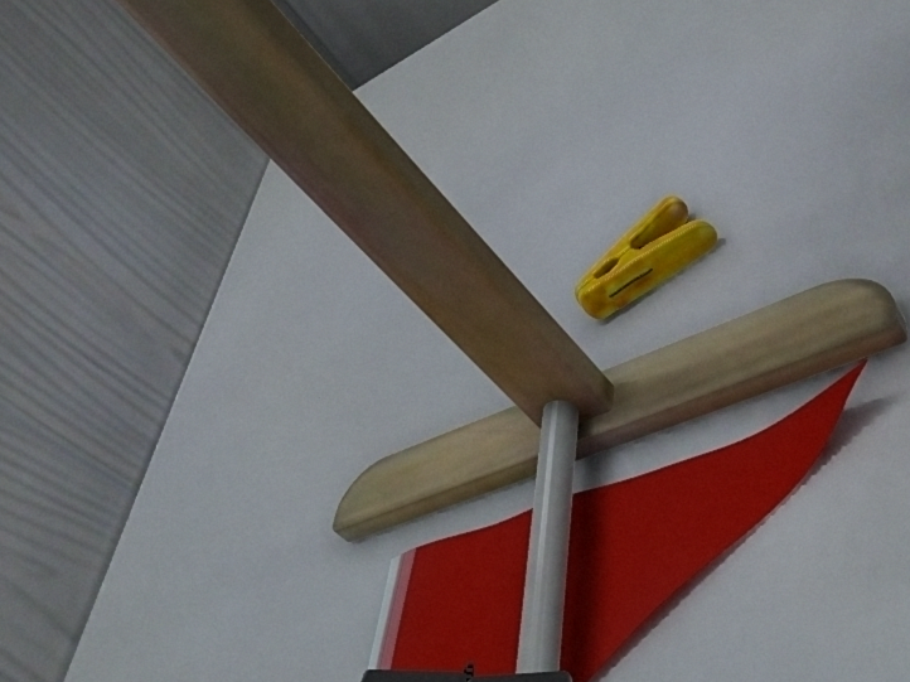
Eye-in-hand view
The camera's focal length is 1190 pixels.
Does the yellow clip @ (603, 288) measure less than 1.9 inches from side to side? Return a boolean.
true
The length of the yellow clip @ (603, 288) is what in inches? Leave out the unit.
2.0
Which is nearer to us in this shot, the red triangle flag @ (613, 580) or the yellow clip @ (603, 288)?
red triangle flag
